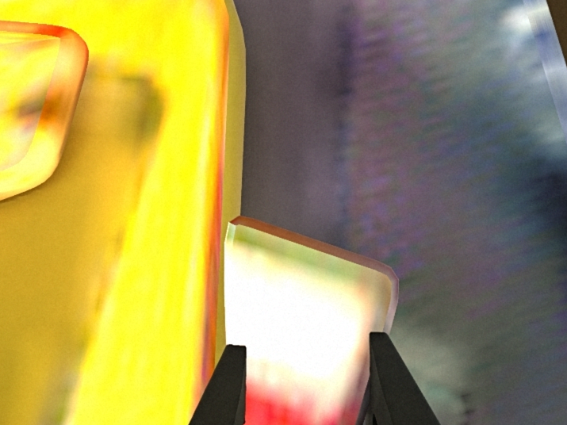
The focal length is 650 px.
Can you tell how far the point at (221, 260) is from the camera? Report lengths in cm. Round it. 17 centimeters
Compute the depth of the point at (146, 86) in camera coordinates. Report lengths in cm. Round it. 17 centimeters
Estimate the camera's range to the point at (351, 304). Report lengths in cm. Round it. 12 centimeters
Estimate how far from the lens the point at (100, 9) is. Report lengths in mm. 171 millimeters
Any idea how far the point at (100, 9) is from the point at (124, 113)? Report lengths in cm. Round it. 3 centimeters
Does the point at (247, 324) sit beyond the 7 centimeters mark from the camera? yes
